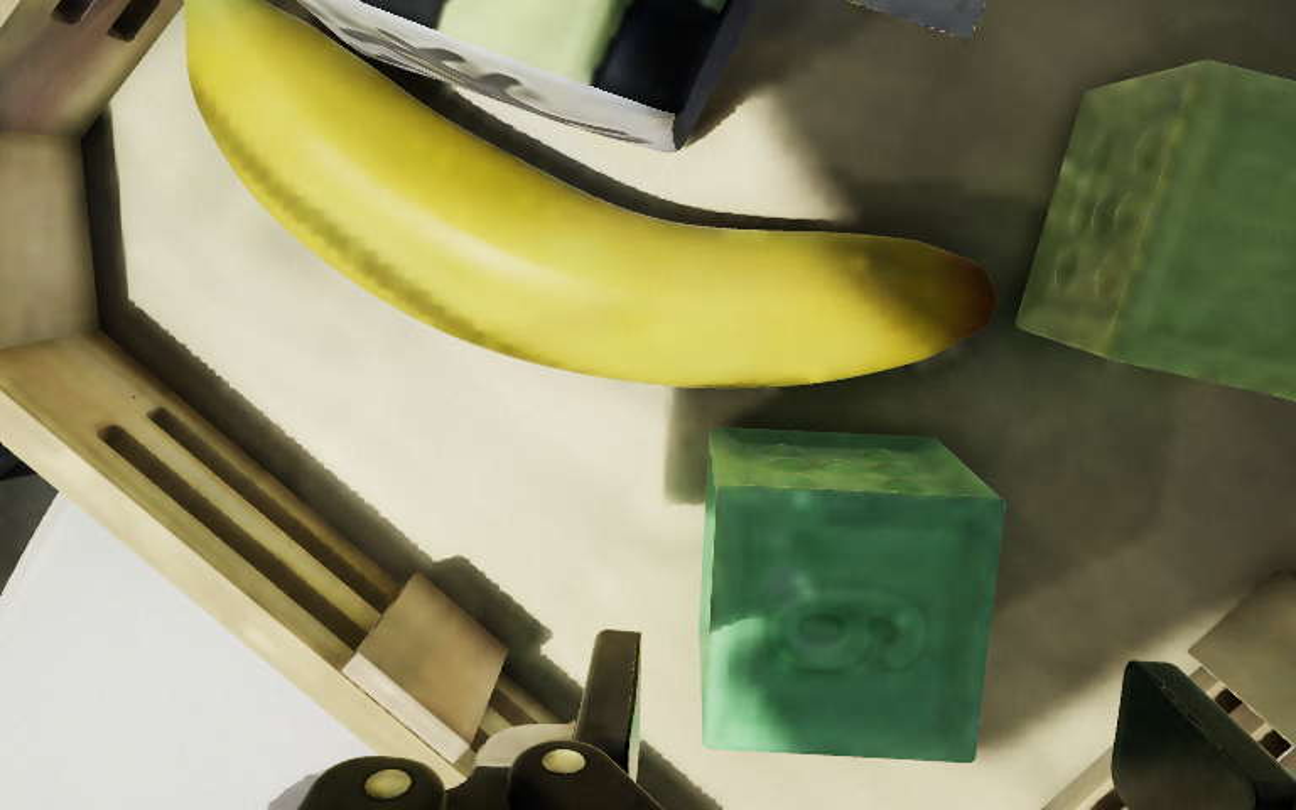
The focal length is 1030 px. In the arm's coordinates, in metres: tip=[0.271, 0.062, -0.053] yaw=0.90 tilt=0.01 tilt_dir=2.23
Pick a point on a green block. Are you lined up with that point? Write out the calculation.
Green block: at (815, 616)
Going straight down, the gripper lands at: (839, 610)
Offset right in the picture: about -0.005 m
Offset up in the picture: about -0.002 m
Picture right, in the arm's axes = (cos(yaw), sin(yaw)) = (cos(0.90), sin(0.90)) = (0.622, 0.783)
Picture up, in the arm's axes = (-sin(yaw), cos(yaw)) = (-0.783, 0.622)
Move = offset right * picture right + offset up * picture up = -0.005 * (0.622, 0.783) + (-0.002) * (-0.783, 0.622) = (-0.002, -0.005) m
Goal = tip + move = (0.271, 0.062) + (-0.002, -0.005) = (0.269, 0.057) m
Length of the move = sqrt((-0.002)^2 + (-0.005)^2) = 0.005 m
Lined up (within 0.02 m)? 0.005 < 0.02, so yes
